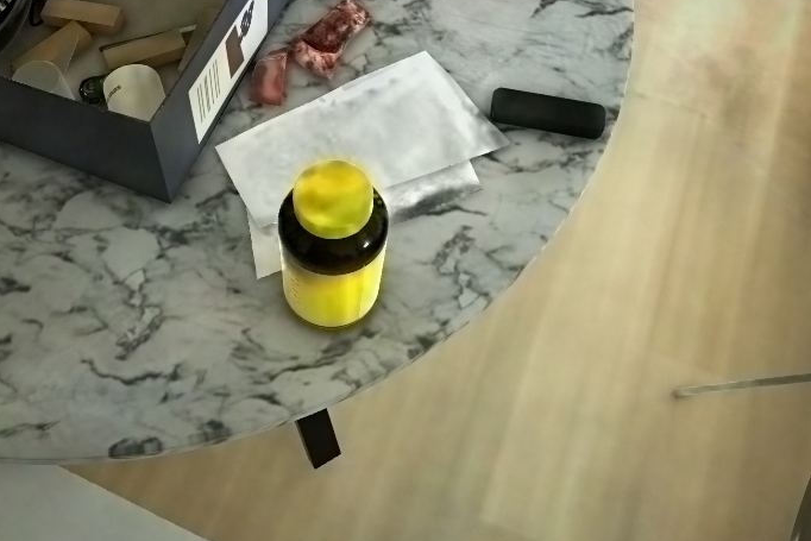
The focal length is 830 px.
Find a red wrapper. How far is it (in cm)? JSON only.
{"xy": [321, 31], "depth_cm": 82.4}
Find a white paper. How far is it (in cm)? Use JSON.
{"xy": [428, 131], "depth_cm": 77.2}
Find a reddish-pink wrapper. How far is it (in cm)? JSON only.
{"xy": [261, 86], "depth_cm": 79.0}
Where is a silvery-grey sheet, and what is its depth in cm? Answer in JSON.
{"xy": [454, 184], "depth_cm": 74.7}
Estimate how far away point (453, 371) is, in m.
1.438
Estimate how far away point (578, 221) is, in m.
1.587
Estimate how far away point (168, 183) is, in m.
0.710
